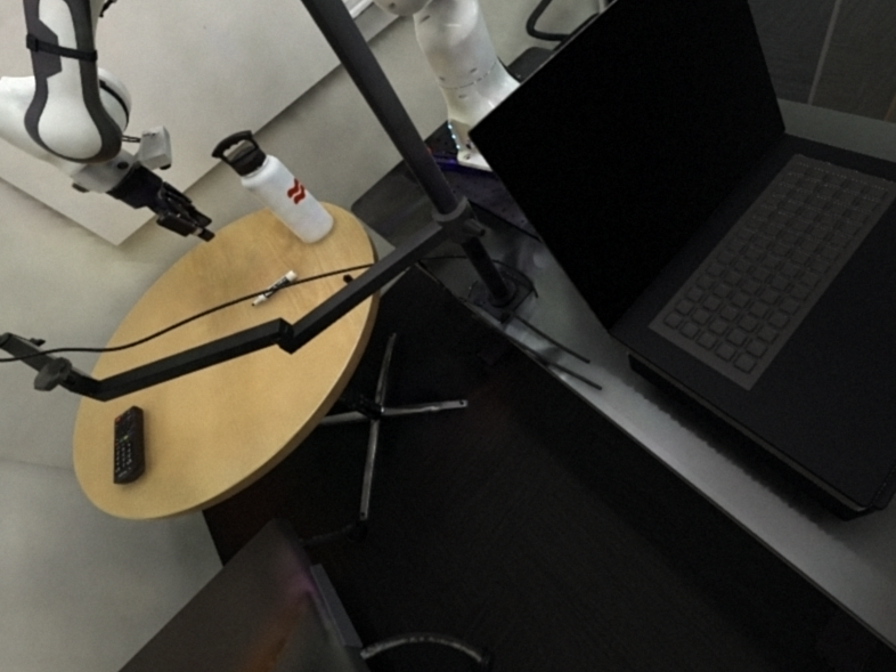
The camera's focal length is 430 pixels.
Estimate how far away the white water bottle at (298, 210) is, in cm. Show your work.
Real span ≈ 21.4 cm
Opposite edges: (256, 168), (324, 237)
Apparent span = √((324 - 256)² + (237 - 168)²) = 97 px
Distance from the camera = focal length × real span / apparent span = 430 × 21.4 / 97 = 94.9 cm
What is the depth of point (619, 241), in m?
0.450
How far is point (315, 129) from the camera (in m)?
1.336
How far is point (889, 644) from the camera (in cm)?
36.5
